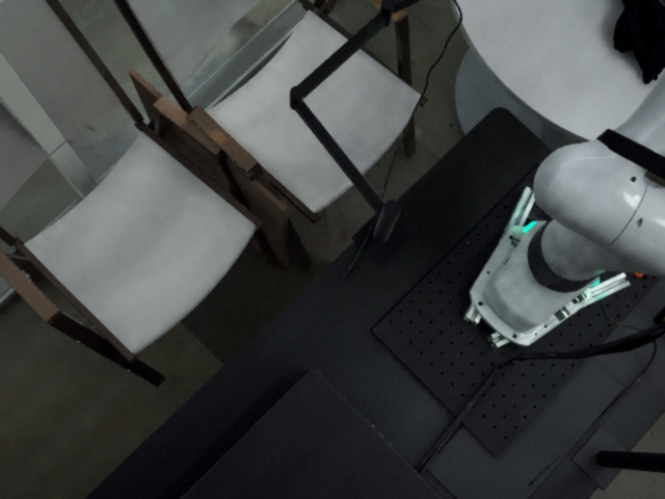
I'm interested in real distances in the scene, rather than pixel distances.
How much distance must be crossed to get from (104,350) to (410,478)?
0.88 metres

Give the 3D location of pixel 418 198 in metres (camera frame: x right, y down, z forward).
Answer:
(0.158, -0.095, 1.459)

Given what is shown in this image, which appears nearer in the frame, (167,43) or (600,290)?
(600,290)

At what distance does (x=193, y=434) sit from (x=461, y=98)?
144.2 centimetres

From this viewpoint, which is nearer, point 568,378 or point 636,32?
point 568,378

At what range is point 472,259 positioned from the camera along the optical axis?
56.10 inches

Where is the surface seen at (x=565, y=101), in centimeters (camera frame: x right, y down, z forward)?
(48.2, -30.6, 163.8)

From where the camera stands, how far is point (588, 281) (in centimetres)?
125.2

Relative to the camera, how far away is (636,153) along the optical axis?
1006 mm

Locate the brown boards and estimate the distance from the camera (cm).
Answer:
(264,197), 173.2 cm

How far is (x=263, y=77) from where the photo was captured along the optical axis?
1.95m

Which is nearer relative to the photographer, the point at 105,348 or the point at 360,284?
the point at 360,284

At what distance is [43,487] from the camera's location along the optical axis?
2077 mm

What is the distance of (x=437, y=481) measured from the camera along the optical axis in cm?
134.3

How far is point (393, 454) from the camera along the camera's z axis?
126.4 centimetres

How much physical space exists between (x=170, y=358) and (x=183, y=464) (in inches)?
34.29

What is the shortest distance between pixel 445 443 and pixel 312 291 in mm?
348

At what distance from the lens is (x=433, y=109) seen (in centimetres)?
239.4
